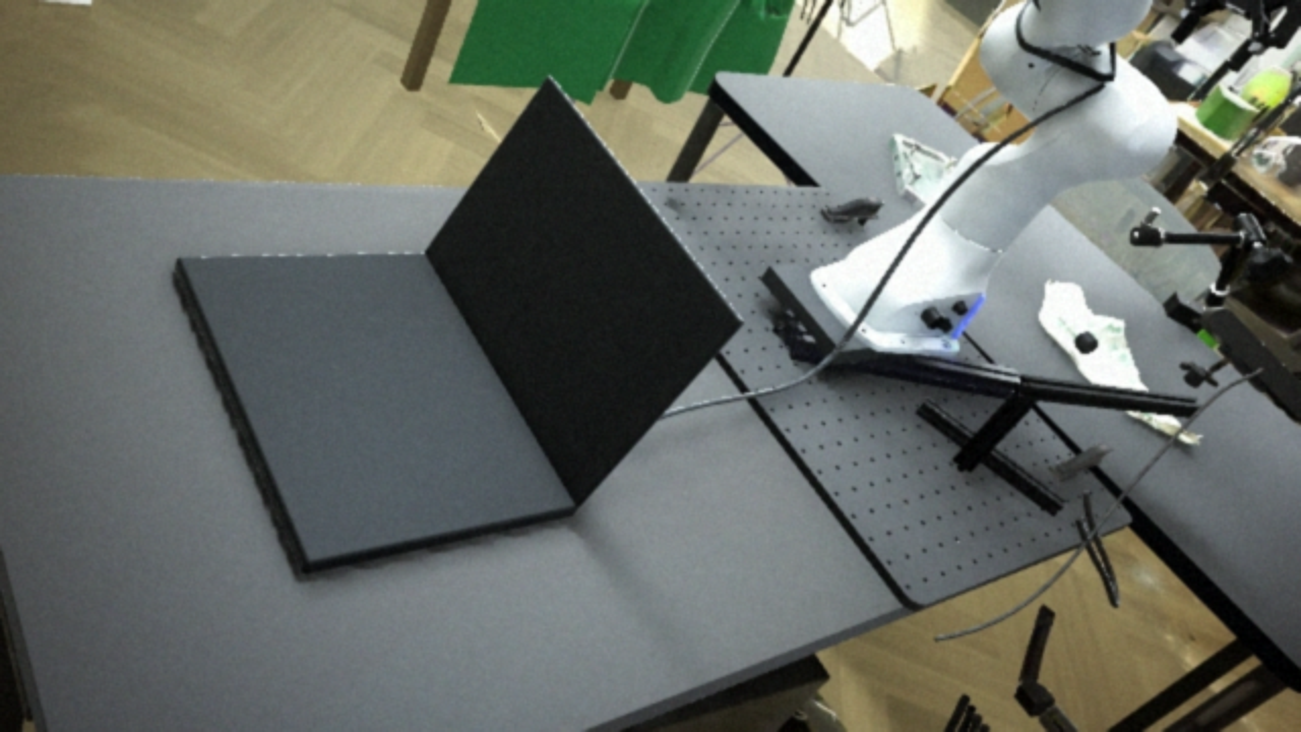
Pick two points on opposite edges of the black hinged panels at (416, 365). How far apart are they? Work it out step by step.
Real span ≈ 38.4 cm
Edge pixels: (250, 447), (678, 238)
Apparent span = √((678 - 250)² + (447 - 238)²) = 476 px
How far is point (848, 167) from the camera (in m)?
1.812
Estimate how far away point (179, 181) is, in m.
1.038
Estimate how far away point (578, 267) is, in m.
0.956
